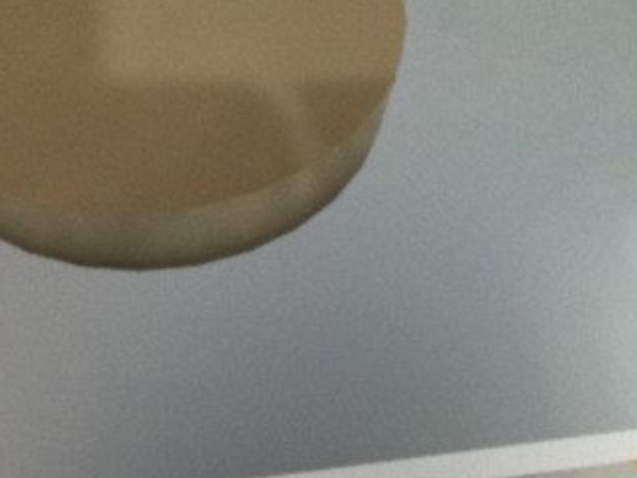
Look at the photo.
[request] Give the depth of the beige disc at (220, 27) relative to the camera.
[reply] Along the camera's viewing axis, the beige disc at (220, 27) is 13.9 centimeters out.
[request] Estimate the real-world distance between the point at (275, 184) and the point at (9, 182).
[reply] In the real scene, the point at (275, 184) and the point at (9, 182) are separated by 4.1 centimeters, point to point.
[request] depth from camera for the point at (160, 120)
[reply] The distance from the camera to the point at (160, 120) is 12.6 centimeters.
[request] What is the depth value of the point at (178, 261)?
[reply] The distance from the camera to the point at (178, 261) comes out to 13.1 centimeters.
